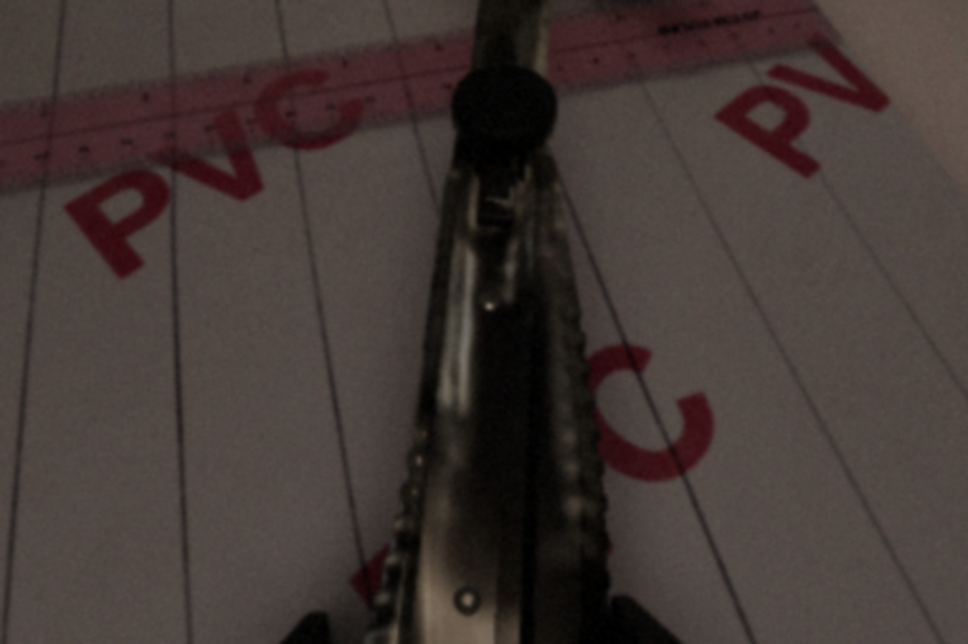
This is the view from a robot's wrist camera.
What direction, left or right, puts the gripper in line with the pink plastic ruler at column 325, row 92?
left
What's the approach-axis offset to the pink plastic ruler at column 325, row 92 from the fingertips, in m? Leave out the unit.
0.101
